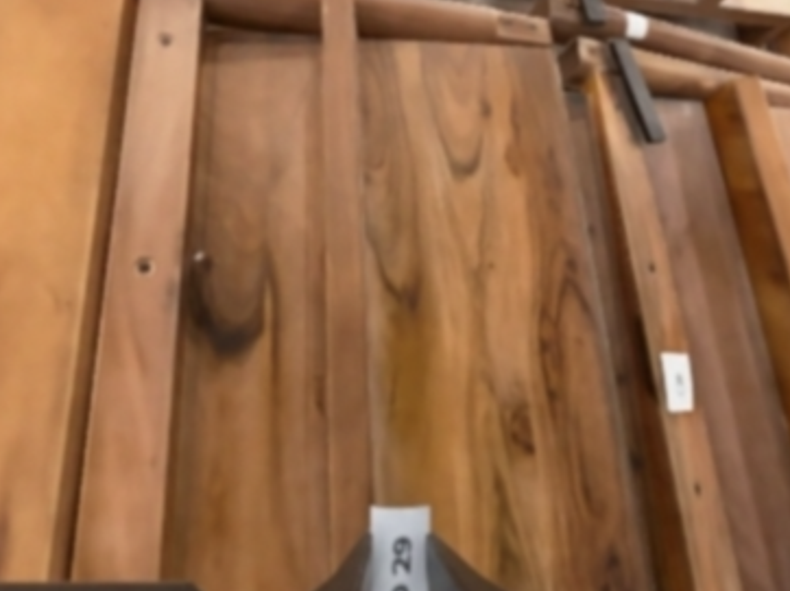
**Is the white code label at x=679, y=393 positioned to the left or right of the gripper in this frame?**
Right.

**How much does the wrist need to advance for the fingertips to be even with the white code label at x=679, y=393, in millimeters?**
136 mm.

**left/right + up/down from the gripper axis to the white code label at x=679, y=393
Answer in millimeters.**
Right: 215 mm, down: 44 mm.

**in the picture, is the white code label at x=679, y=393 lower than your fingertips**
No.

